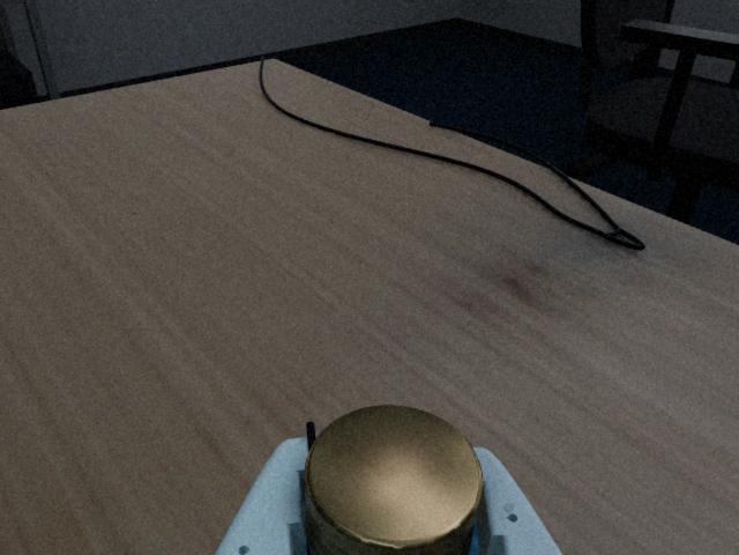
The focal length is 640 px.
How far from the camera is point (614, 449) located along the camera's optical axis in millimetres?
305

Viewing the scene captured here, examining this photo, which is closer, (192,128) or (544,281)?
(544,281)

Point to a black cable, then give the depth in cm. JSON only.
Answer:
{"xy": [631, 237], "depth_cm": 46.0}

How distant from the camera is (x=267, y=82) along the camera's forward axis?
30.14 inches

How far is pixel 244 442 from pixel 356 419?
210mm

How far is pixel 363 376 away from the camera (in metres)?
0.343

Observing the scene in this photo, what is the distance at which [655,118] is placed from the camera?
52.69 inches

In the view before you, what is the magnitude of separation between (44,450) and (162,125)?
1.381ft

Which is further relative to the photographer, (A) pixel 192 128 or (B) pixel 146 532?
(A) pixel 192 128

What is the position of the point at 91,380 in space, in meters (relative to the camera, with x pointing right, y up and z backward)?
(-0.147, -0.055, -0.335)

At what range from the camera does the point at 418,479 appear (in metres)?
0.099

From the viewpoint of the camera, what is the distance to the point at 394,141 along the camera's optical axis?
620 millimetres

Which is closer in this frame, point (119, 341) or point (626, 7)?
point (119, 341)

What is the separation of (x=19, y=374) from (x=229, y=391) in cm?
11.4

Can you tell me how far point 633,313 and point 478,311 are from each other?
0.097m

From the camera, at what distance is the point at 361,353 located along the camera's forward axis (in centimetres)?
35.9

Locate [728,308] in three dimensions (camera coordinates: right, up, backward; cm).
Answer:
(22.7, -1.9, -40.3)

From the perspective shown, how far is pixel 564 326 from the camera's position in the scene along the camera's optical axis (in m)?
0.383
